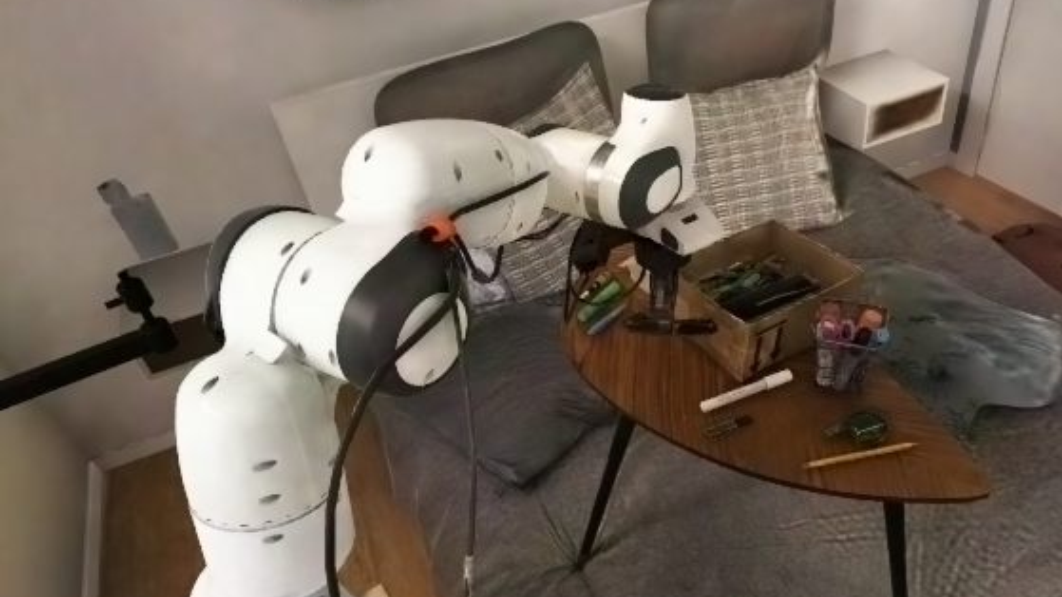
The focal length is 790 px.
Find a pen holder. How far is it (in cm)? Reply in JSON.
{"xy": [848, 388], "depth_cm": 113.5}
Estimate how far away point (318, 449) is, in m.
0.566
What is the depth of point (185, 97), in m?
1.951
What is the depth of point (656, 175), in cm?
85.3
